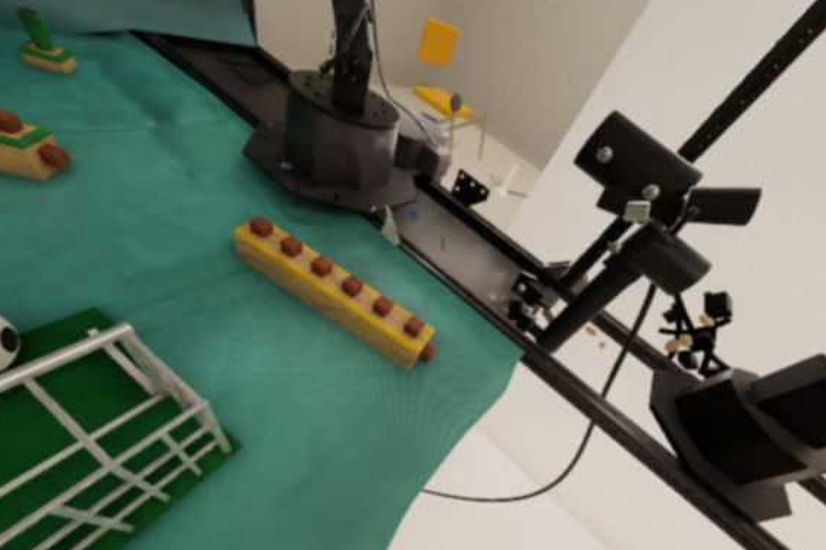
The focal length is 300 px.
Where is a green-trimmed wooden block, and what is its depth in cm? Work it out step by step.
Position in the image: (41, 53)
Edges: (22, 56), (49, 34)
Size in the image = √((49 - 22)² + (56 - 34)²) = 35 px
True size ≈ 3.8 cm
Distance from the camera = focal length · true size / size in the image = 300 · 3.8 / 35 = 32.6 cm
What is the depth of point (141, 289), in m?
0.23
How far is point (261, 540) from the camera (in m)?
0.17
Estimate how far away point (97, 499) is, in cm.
14.9
